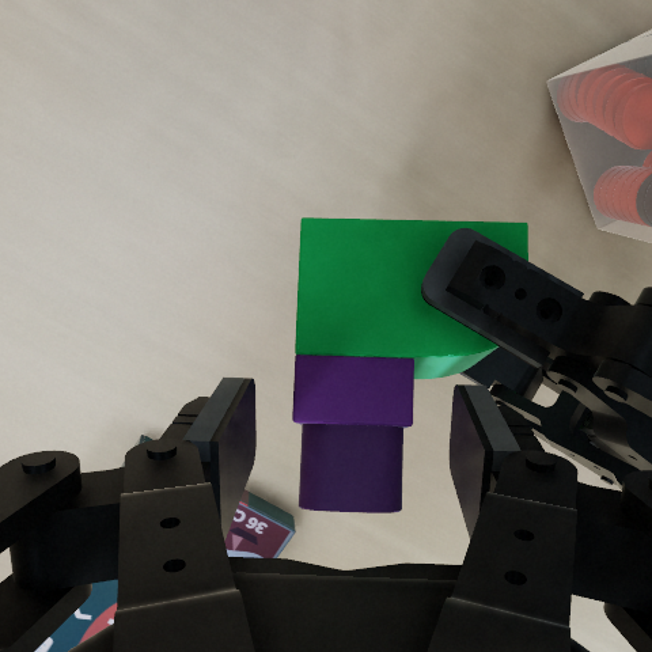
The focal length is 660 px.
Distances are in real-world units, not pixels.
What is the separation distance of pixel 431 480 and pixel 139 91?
25.3 cm

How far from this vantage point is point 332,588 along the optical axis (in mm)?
80

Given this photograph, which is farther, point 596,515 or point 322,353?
point 322,353

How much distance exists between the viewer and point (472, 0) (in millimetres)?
309

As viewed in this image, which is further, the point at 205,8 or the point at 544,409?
the point at 205,8

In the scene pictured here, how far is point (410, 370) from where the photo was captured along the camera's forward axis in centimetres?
17.4

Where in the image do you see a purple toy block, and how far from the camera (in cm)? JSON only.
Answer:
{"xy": [340, 433], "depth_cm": 17.3}

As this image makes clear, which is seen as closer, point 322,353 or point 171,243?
point 322,353

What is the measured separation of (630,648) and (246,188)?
0.372 meters

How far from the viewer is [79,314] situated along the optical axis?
336 mm

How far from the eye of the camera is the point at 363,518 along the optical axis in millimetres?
377

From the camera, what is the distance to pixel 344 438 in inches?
6.82

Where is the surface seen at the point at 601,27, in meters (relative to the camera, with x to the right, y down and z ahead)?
(0.132, -0.143, 0.315)

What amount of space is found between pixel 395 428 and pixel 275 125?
193mm

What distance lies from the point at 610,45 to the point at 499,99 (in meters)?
0.059

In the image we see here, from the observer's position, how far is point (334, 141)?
32.2 centimetres

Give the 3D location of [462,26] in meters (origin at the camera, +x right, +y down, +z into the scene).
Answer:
(0.064, -0.141, 0.312)

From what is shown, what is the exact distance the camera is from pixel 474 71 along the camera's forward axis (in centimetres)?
31.7
